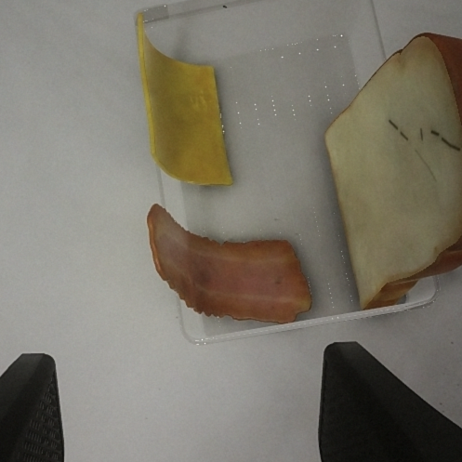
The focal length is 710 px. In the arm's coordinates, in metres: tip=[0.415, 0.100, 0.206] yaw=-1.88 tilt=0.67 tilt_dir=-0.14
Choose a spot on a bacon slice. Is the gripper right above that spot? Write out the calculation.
Bacon slice: at (242, 286)
Spot straight below the gripper: (253, 415)
Error right in the picture ~ -0.003 m
Error up in the picture ~ 0.074 m
Picture right, in the arm's axes = (cos(yaw), sin(yaw)) = (cos(-1.88), sin(-1.88)) = (-0.304, -0.953)
Picture up, in the arm's axes = (-sin(yaw), cos(yaw)) = (0.953, -0.304)
Move = error right * picture right + error up * picture up = -0.003 * (-0.304, -0.953) + 0.074 * (0.953, -0.304) = (0.071, -0.020) m
New position = tip + move = (0.415, 0.100) + (0.071, -0.020) = (0.486, 0.080) m
Length of the move = sqrt(0.071**2 + (-0.020)**2) = 0.074 m
Lined up (within 0.02 m)? 0.074 >= 0.02, so no
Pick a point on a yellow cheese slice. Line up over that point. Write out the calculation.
Yellow cheese slice: at (181, 157)
Spot straight below the gripper: (253, 415)
Error right in the picture ~ -0.034 m
Error up in the picture ~ 0.148 m
Picture right, in the arm's axes = (cos(yaw), sin(yaw)) = (cos(-1.88), sin(-1.88)) = (-0.304, -0.953)
Picture up, in the arm's axes = (-sin(yaw), cos(yaw)) = (0.953, -0.304)
Move = error right * picture right + error up * picture up = -0.034 * (-0.304, -0.953) + 0.148 * (0.953, -0.304) = (0.151, -0.013) m
New position = tip + move = (0.415, 0.100) + (0.151, -0.013) = (0.566, 0.087) m
Length of the move = sqrt(0.151**2 + (-0.013)**2) = 0.152 m
Lined up to begin with (within 0.02 m)? 0.152 >= 0.02, so no
